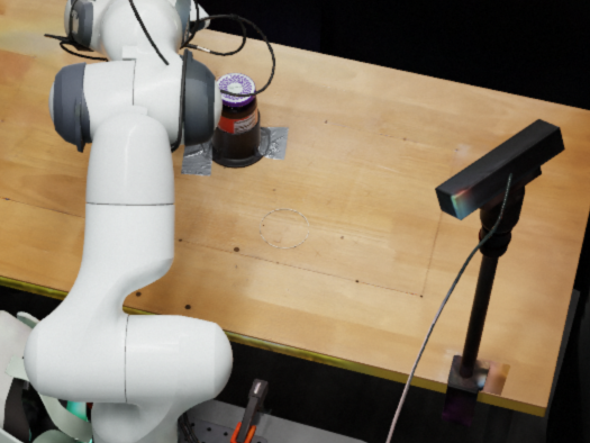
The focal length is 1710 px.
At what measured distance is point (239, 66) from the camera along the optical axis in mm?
2923

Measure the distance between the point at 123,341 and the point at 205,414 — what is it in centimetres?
47.4

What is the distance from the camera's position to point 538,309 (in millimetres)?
2625

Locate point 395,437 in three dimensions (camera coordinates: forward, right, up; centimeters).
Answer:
(347.4, 20.3, -43.9)

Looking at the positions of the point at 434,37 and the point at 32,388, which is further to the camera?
the point at 434,37

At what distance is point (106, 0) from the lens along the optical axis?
7.682 ft

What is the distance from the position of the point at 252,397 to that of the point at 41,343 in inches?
19.28

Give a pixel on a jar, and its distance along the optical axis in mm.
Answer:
(239, 117), 2715 mm

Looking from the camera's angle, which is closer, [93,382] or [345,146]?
[93,382]

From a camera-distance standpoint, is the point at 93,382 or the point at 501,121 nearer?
the point at 93,382

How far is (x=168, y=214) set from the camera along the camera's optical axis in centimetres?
208.4

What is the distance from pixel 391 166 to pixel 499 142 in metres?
0.189

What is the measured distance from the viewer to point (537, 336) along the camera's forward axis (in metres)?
2.595

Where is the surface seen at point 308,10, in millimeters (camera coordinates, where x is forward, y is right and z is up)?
(3176, 25, 391)

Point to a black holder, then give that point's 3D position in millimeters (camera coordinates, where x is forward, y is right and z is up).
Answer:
(232,151), at (2774, -102, 114)

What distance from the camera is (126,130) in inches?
81.11

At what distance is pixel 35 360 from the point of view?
207.3 centimetres

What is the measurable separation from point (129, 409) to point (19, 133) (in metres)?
0.795

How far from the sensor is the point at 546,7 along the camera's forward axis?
3.083 metres
